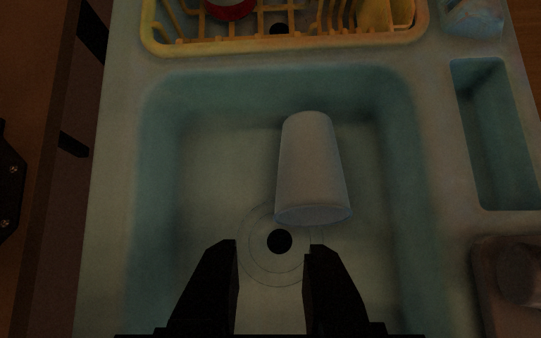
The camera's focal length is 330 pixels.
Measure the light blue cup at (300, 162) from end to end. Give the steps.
Physical span ~ 8.0 cm
Edge pixels: (290, 116), (315, 226)
Span in the image = sqrt((315 - 290)**2 + (226 - 116)**2) = 113 px
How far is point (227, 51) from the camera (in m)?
0.208
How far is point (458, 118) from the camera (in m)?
0.193
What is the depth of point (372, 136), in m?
0.253
